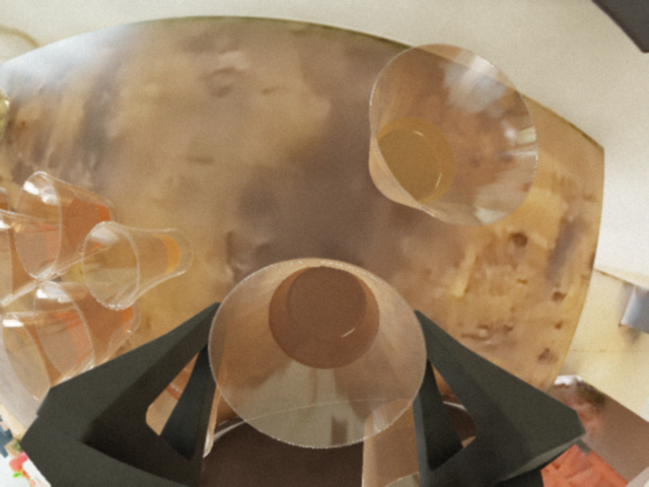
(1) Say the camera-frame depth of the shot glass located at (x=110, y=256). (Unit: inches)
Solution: 5.0 inches
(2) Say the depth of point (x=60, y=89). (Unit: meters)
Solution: 0.165 meters
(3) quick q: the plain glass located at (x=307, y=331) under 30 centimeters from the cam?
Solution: yes
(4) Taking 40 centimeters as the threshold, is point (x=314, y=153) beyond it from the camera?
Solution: no
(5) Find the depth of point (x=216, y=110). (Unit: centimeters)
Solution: 17.1 centimeters
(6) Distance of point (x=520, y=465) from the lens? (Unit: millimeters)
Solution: 32 millimeters
